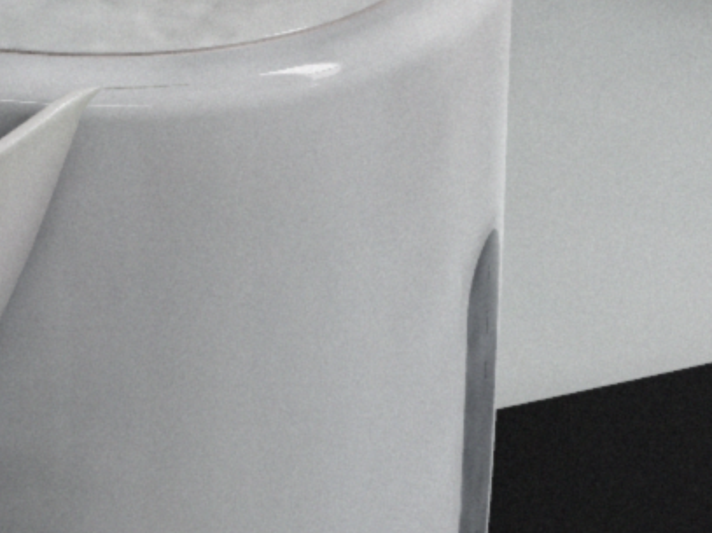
In the real scene, the spot at (651, 422) and the spot at (231, 131) are separated by 0.26m, point to point.
Of the pair the spot at (324, 65) and the spot at (651, 422), the one farther out is the spot at (651, 422).
The segment joining the spot at (499, 252) and the spot at (516, 439) has a length of 0.19m.
The real-world distance between the spot at (105, 366) and the spot at (324, 65) is approximately 0.05m.
The estimated depth of the spot at (231, 238) from the camera is 0.49m.
In the comparison between the spot at (231, 131) and the spot at (516, 439), the closer to the camera is the spot at (231, 131).
